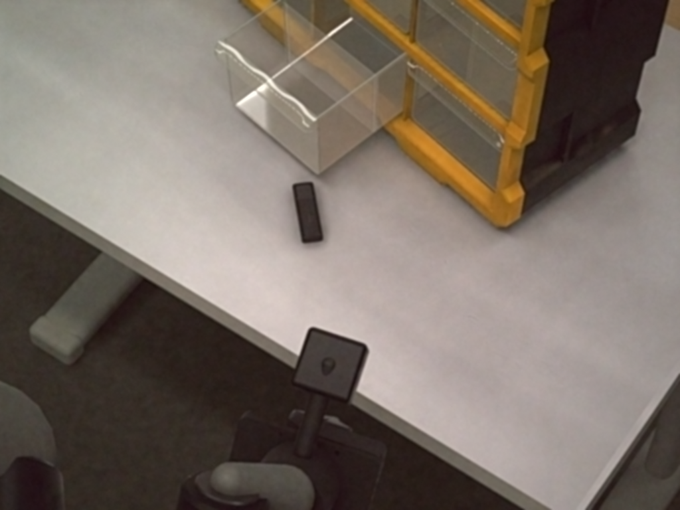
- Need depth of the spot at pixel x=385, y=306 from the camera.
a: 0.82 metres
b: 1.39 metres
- b
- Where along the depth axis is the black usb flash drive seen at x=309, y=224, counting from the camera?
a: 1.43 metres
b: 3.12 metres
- a
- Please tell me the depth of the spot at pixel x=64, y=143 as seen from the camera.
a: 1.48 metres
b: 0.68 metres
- a
